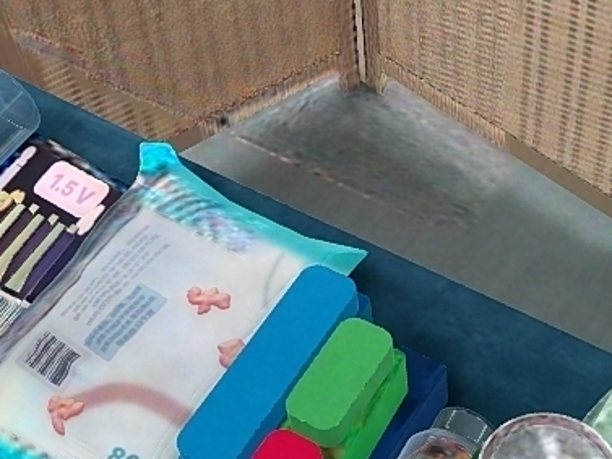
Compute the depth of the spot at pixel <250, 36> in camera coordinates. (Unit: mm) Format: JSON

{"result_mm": 1637}

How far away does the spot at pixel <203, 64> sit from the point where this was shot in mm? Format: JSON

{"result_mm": 1624}

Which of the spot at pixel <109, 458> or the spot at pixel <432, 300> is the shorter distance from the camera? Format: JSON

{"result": "spot at pixel <109, 458>"}

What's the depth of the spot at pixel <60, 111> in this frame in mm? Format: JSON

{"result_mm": 790}

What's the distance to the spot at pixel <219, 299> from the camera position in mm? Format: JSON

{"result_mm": 617}

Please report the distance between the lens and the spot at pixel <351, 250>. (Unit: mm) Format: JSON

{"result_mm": 658}

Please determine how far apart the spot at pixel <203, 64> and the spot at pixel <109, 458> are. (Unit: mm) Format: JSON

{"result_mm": 1100}

